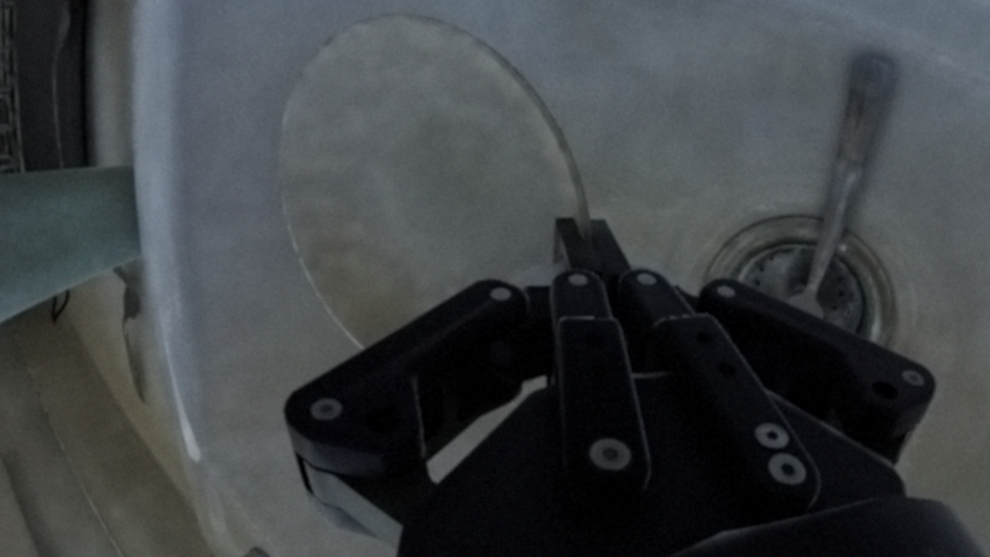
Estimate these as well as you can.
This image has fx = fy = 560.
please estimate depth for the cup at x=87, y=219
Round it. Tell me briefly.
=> Close to 25 centimeters.
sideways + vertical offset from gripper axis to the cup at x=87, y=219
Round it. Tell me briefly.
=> You'd move 24 centimeters left and 2 centimeters down.
